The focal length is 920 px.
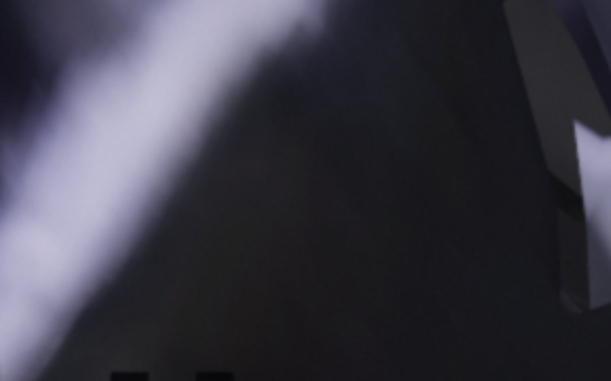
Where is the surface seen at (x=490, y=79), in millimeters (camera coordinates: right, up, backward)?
(21, 13, -108)

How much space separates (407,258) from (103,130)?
35mm

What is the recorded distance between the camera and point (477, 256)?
101mm

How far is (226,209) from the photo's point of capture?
0.336ft

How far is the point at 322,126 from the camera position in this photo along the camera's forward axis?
0.336ft

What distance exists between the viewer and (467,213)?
0.333 ft

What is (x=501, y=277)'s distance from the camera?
0.329 feet

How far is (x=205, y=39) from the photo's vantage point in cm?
9.6

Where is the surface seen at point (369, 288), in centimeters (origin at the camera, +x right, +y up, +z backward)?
(0.7, -1.1, -10.4)

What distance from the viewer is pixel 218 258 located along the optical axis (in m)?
0.104

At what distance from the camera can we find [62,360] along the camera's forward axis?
0.101 m

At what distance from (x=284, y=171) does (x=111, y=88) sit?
0.022 meters

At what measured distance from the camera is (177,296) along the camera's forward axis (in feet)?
0.339

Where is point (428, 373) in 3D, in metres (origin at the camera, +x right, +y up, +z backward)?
(0.013, -0.019, -0.102)
